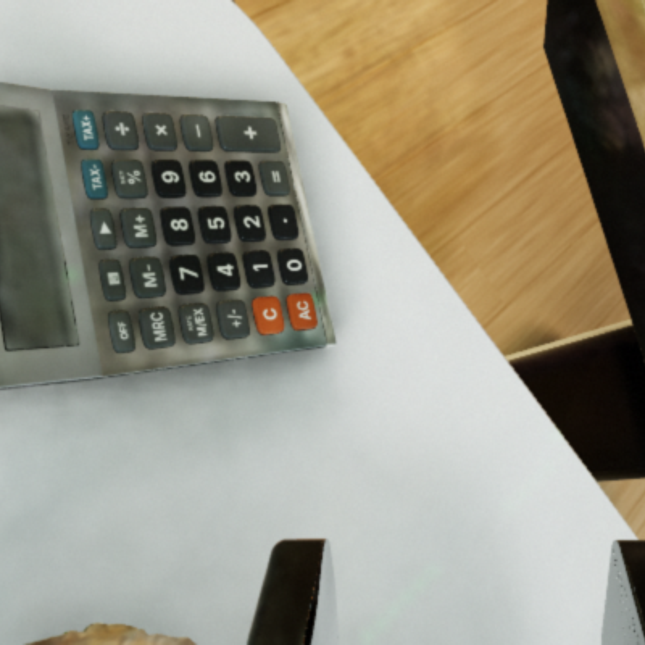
point <199, 203> lateral side vs the fingertips: Left.
sideways move to point <52, 18>: 14.8 centimeters to the left.
gripper approach offset of point <52, 18>: 24.5 centimeters.
point <199, 203> along-axis offset from the jaw tips: 21.3 centimeters.
